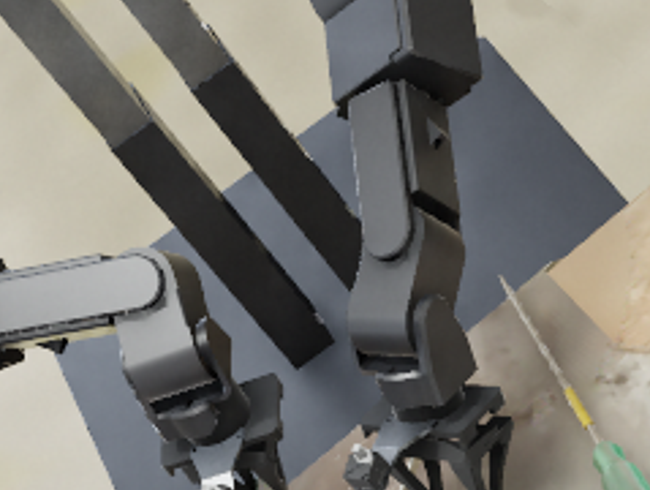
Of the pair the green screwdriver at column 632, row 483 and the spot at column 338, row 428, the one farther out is the spot at column 338, row 428.
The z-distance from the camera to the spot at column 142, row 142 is 2.29 m.
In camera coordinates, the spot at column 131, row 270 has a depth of 1.84 m.
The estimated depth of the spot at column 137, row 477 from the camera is 2.51 m.
